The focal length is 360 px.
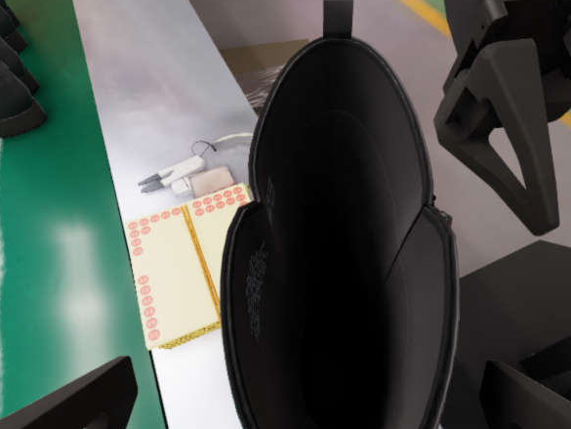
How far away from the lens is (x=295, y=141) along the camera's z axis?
16.4 cm

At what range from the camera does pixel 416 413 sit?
7.9 centimetres

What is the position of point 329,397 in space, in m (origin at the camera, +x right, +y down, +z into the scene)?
(0.041, 0.170, 0.334)

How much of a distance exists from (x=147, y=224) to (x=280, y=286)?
0.35 metres

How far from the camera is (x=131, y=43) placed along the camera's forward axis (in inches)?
30.16

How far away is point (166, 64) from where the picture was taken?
71.5 centimetres

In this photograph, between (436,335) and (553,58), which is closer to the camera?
(436,335)

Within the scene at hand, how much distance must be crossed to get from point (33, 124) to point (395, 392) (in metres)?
0.76

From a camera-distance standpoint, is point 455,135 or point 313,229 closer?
point 455,135

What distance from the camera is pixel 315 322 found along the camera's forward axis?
0.37 meters

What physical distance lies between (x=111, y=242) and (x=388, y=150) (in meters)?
0.48

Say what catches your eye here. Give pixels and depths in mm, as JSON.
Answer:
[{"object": "black boot", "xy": [378, 312], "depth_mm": 171}, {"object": "thread snips", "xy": [195, 165], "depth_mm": 546}]

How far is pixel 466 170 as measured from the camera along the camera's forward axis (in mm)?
1457

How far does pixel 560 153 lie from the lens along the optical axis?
4.793 feet

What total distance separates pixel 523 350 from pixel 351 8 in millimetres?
977

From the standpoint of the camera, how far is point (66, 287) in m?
0.49

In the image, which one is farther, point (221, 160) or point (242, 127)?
point (242, 127)

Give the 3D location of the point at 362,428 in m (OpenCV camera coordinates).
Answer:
(0.032, 0.088, 0.147)
